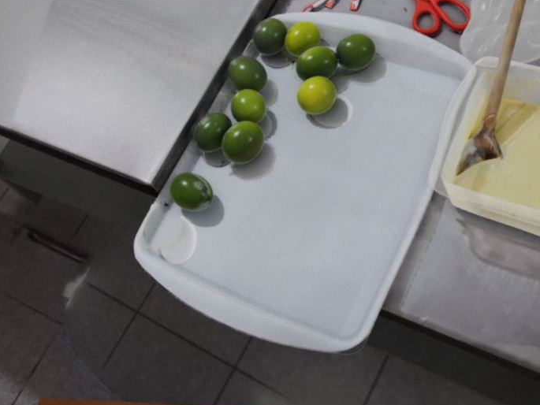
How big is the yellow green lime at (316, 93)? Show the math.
Physical span: about 4.9 cm
Endpoints: (316, 76), (316, 114)
Span in the image = 114 - 76 = 38 px
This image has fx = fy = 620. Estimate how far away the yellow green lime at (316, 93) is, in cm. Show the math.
Depth = focal length * physical span / span in the image = 620 * 4.9 / 38 = 79.9 cm
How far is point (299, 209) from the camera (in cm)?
78.4
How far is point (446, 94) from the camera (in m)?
0.81
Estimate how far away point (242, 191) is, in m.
0.82
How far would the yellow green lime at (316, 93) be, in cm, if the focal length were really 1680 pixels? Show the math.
Depth = focal length * physical span / span in the image = 1680 * 4.9 / 38 = 216.6 cm
